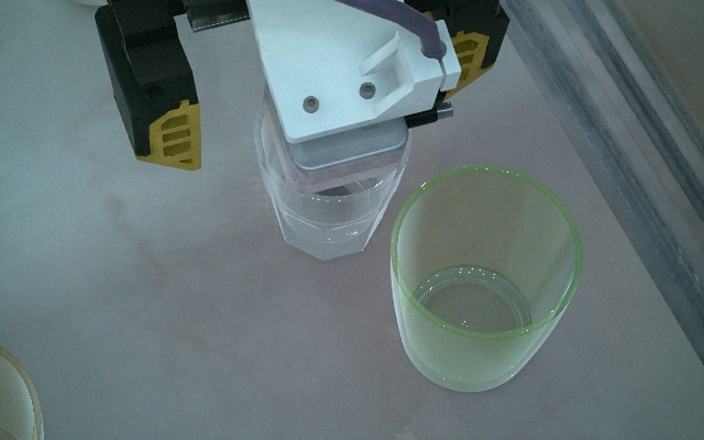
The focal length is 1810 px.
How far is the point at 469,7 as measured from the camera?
0.665 metres

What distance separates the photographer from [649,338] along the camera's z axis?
768mm

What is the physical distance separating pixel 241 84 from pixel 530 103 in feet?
0.429

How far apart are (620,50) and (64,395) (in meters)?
0.319

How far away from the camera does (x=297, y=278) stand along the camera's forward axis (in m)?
0.774

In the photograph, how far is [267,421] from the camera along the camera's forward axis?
745mm

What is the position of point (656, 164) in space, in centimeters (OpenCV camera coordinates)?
(14.2, -2.6, 84.6)

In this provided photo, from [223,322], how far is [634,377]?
174mm

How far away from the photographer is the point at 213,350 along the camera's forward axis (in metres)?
0.758

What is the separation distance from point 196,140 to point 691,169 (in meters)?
0.268

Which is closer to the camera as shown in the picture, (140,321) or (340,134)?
(340,134)

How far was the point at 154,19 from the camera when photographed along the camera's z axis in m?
0.661

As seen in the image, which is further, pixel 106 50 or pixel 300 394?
pixel 300 394

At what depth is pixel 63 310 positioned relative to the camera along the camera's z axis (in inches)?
30.04

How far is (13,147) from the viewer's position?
0.796m

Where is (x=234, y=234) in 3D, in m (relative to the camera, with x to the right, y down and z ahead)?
(-0.051, 0.006, 0.782)

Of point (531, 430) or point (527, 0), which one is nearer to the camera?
point (531, 430)

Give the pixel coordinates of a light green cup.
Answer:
(485, 322)
